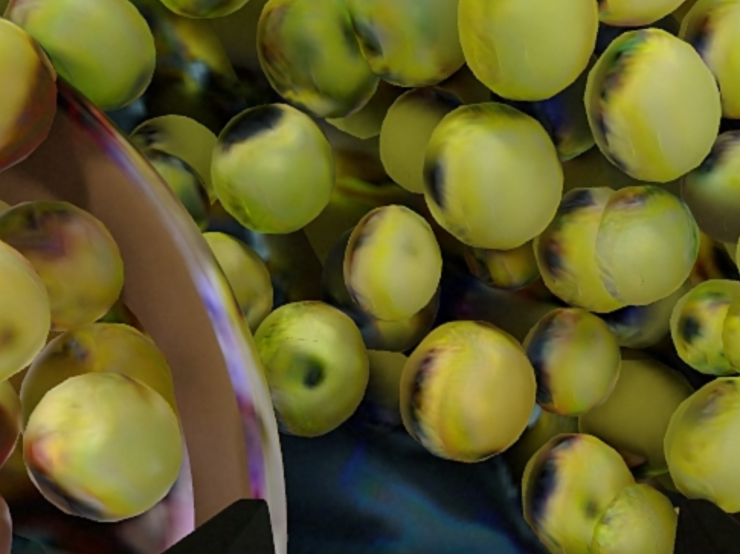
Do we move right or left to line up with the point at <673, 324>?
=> right
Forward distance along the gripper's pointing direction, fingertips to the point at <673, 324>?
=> approximately 5.7 inches
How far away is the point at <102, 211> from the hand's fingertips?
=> approximately 5.8 inches
